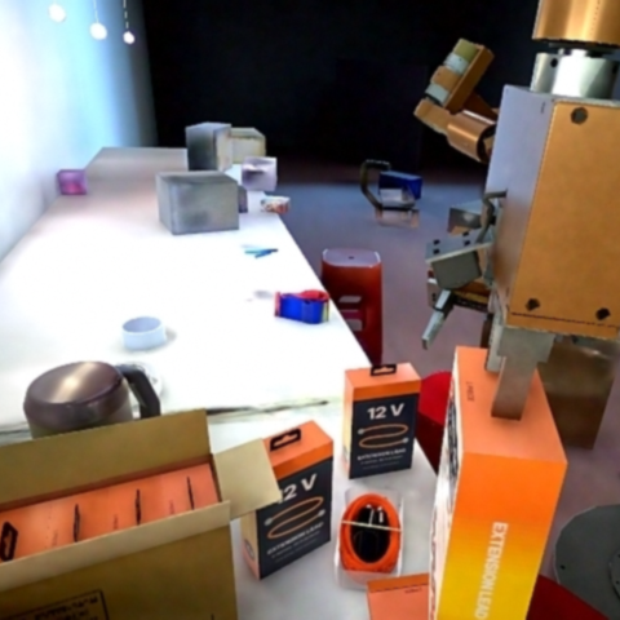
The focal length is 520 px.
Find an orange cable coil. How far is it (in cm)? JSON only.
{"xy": [380, 528], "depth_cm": 73.5}
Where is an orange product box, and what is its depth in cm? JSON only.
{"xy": [390, 408], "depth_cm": 81.7}
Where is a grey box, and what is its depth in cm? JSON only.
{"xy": [215, 190], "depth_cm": 192.7}
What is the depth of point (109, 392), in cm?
66.2
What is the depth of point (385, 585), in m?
0.618
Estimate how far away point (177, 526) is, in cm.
47.2
